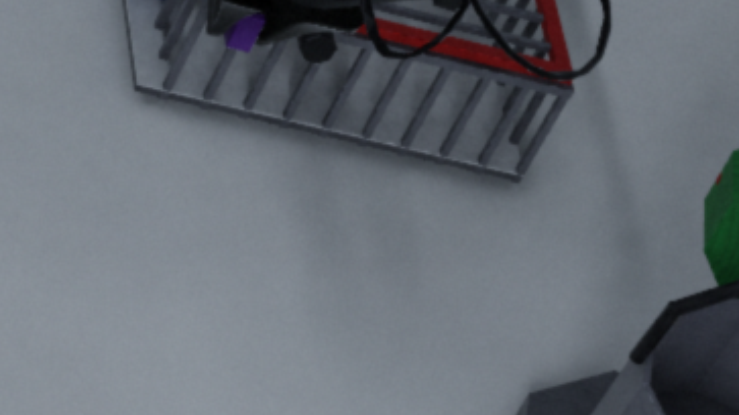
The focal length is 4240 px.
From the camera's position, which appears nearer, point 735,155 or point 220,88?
point 735,155

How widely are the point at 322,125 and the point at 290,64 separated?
0.040m

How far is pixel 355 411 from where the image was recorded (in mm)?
1799

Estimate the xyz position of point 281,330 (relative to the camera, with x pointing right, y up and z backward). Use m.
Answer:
(-0.038, -0.053, -1.819)

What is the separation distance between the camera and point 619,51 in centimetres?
208.1

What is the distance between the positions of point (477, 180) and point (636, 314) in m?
0.098

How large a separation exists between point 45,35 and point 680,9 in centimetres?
37.9

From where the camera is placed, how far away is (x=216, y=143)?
1.896 m

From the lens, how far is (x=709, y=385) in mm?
1759

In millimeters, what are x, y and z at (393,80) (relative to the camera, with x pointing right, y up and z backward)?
(11, 57, -1908)

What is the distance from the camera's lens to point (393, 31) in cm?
189.2

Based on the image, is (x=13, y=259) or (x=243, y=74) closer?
(x=13, y=259)

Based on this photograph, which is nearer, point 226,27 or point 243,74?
point 226,27

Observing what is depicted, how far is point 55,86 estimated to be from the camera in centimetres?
187.8

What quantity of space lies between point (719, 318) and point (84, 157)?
30.2cm

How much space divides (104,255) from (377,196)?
0.161m

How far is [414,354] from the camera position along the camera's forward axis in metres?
1.843

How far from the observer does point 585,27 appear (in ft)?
6.837

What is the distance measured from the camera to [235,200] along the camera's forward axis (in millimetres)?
1871

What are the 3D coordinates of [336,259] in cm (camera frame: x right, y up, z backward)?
(-1.4, -2.3, -187.0)

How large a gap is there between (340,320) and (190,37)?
14.5 centimetres
